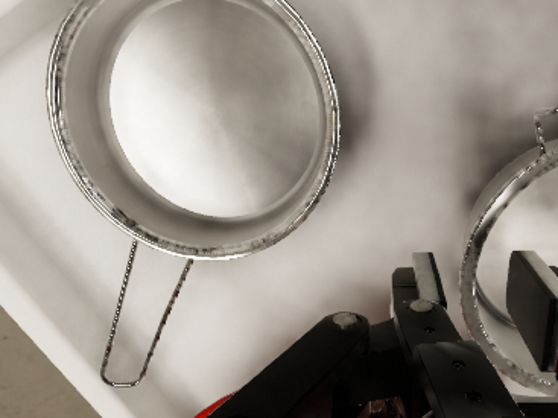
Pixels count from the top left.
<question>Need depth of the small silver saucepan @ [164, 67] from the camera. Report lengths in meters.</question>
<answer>0.200 m or so.</answer>
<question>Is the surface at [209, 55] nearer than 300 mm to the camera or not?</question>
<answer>yes</answer>
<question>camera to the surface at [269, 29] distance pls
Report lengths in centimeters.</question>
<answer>It's 18.9 cm away.</answer>
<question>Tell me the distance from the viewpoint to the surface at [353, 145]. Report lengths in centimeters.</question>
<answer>Roughly 19.6 cm from the viewpoint.</answer>
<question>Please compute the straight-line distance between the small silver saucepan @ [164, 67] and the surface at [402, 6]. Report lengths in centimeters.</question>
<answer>About 8.8 cm.</answer>
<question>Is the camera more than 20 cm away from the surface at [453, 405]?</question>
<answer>no</answer>
